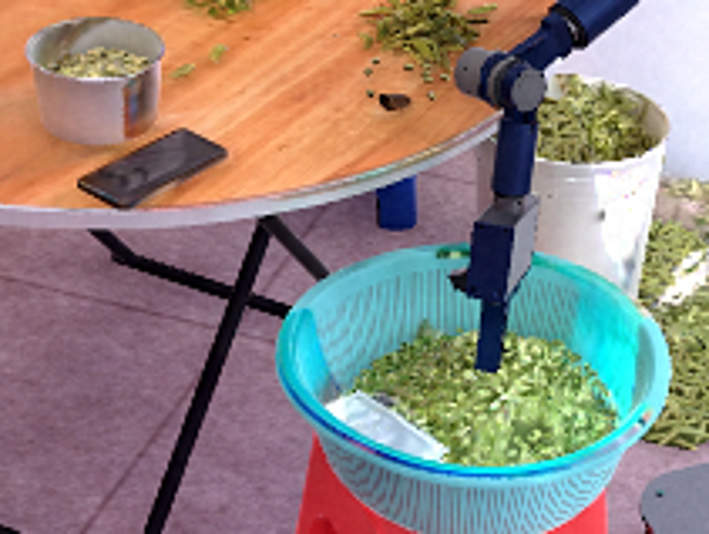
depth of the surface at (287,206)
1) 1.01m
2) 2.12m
2
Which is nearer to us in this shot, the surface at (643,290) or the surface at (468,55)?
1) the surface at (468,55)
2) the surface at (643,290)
1
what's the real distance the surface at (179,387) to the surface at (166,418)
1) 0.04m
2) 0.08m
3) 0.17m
2
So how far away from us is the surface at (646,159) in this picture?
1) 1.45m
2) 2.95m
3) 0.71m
2
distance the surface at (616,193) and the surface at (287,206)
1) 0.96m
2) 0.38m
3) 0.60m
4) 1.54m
1
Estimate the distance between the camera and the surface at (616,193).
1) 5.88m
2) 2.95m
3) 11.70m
2
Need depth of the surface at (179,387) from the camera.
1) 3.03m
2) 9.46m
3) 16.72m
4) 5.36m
1
